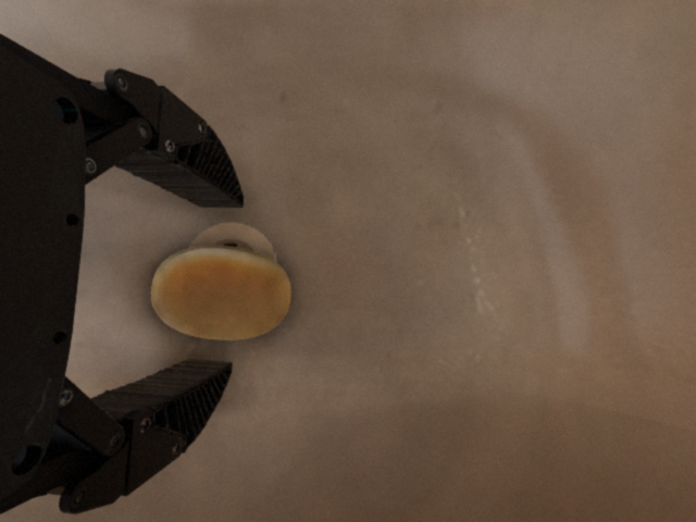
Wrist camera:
**Homework: given the wrist camera view, must the robot's hand move up or down to point directly at pixel (241, 228)?**
up

**Does pixel (287, 291) appear on the left or right relative to the tool tip?**
right

**how far do I still have to push forward to be even with pixel (271, 253)**
approx. 1.8 centimeters

**From the wrist cam's point of view, where is pixel (271, 253) relative to the gripper's aim, horizontally and vertically?**
right: 2.1 centimeters; up: 1.9 centimeters

**What's the image-vertical offset of pixel (287, 291) from the gripper's line in the wrist camera?**
down: 0.5 centimeters

**How much approach distance remains between the fingertips and pixel (241, 228)?**
approx. 1.4 centimeters

**Estimate how far from the lens pixel (287, 291) is.**
approx. 19.5 centimeters

